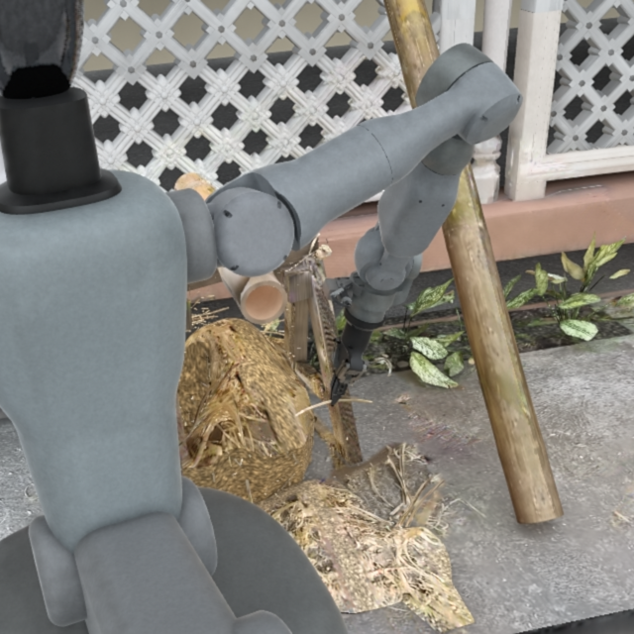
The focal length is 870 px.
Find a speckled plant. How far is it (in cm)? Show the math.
Location: (600, 255)
Edges: (570, 274), (626, 238)
Apparent span = sqrt((626 - 570)**2 + (274 - 238)**2) = 67 px
True span ~ 16.1 cm
Depth = focal length * true span / apparent span = 870 * 16.1 / 67 = 209.1 cm
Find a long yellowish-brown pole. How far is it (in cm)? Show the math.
Location: (512, 438)
Edges: (471, 351), (514, 339)
Apparent span = sqrt((514 - 471)**2 + (351 - 339)**2) = 45 px
True span ~ 8.3 cm
Depth = focal length * true span / apparent span = 870 * 8.3 / 45 = 160.5 cm
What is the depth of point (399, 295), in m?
1.439
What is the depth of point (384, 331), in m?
2.291
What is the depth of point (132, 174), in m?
1.000
